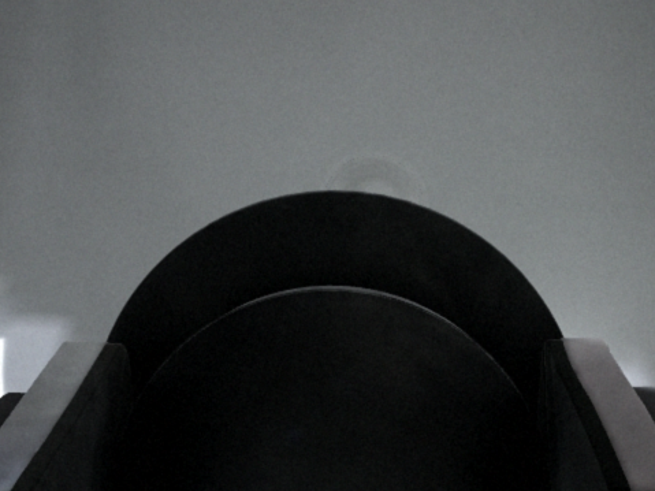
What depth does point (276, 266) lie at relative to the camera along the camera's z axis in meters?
0.125

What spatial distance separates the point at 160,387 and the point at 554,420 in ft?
0.133

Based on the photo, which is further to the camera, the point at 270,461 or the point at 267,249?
the point at 267,249

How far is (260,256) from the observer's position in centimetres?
12.5

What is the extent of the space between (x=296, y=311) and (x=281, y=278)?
17mm

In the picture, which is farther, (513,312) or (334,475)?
(513,312)

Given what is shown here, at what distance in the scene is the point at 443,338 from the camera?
0.352ft

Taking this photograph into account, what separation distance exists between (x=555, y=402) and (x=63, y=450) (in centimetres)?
4.9

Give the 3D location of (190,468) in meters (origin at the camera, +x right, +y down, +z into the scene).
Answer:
(-0.013, 0.022, 0.106)

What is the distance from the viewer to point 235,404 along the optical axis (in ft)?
0.344

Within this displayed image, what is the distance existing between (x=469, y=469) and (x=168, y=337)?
40mm

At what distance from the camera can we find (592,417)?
10.0 centimetres

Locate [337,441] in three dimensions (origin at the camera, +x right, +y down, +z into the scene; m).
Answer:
(0.001, 0.019, 0.104)

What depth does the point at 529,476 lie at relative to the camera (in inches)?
4.26

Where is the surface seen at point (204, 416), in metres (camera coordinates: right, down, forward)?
(-0.012, 0.017, 0.106)

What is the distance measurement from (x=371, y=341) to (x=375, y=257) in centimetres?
2.1

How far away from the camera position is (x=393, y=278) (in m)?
0.124

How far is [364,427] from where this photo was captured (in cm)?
10.4

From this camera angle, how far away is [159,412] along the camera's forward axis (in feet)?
0.355

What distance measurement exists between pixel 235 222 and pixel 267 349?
0.026 meters
